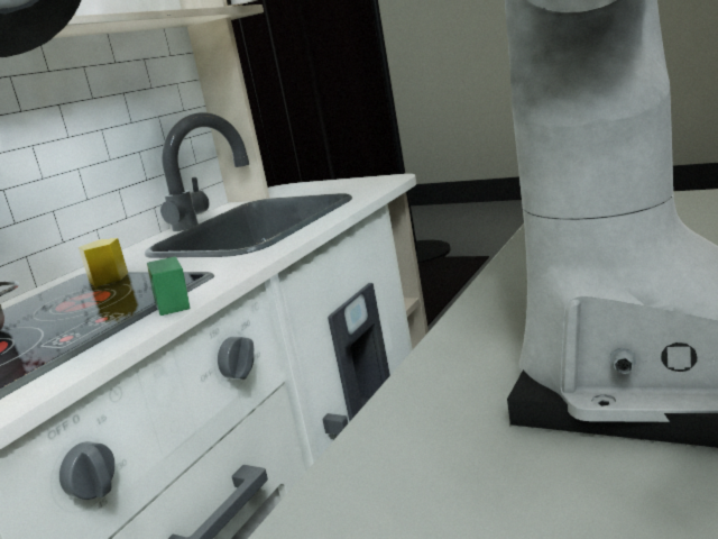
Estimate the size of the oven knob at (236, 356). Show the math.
Physical span ≈ 3.8 cm
Edge pixels: (236, 336), (236, 379)
Span in the image = 379 − 336 = 43 px
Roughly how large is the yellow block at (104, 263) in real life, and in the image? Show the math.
Physical span ≈ 4.6 cm
Edge pixels: (97, 240), (110, 282)
Span in the image = √((110 − 97)² + (282 − 240)²) = 44 px
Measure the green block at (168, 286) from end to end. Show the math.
Physical span ≈ 4.9 cm
Edge pixels: (163, 259), (174, 313)
Span in the image = √((174 − 163)² + (313 − 259)²) = 55 px
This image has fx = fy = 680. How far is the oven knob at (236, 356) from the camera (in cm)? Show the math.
Distance = focal length × physical span ÷ span in the image = 680 × 3.8 ÷ 43 = 60.1 cm
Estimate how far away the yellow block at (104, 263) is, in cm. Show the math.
Distance = focal length × physical span ÷ span in the image = 680 × 4.6 ÷ 44 = 71.1 cm
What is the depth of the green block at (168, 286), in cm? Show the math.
Distance = focal length × physical span ÷ span in the image = 680 × 4.9 ÷ 55 = 60.6 cm
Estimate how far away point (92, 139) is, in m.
0.812
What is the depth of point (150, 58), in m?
0.891
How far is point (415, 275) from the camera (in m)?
1.018
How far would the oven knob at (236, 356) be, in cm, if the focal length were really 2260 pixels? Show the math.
Distance = focal length × physical span ÷ span in the image = 2260 × 3.8 ÷ 43 = 199.7 cm
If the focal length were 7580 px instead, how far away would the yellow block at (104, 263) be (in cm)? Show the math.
Distance = focal length × physical span ÷ span in the image = 7580 × 4.6 ÷ 44 = 792.5 cm
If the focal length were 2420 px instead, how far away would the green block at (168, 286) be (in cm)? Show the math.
Distance = focal length × physical span ÷ span in the image = 2420 × 4.9 ÷ 55 = 215.6 cm
